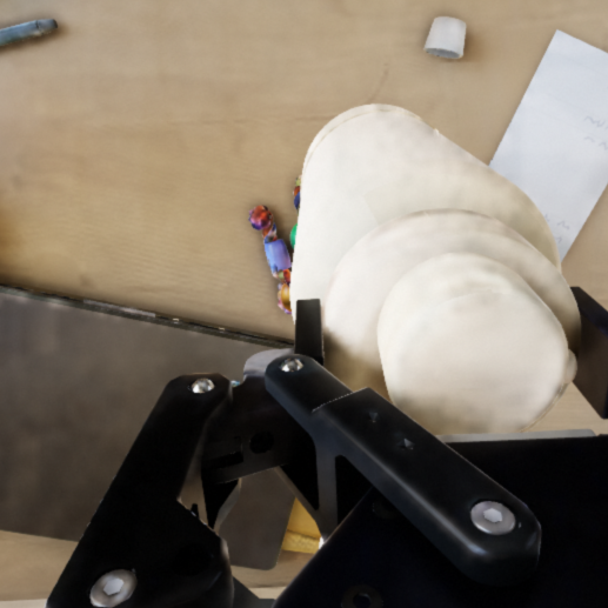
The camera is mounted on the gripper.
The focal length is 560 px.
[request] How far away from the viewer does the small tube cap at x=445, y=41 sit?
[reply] 35.8 centimetres
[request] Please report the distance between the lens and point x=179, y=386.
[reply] 11.6 centimetres
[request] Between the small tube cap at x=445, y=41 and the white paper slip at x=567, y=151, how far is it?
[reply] 12.9 centimetres
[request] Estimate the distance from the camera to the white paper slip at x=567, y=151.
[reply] 40.7 centimetres
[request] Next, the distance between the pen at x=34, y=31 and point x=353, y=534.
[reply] 40.7 centimetres
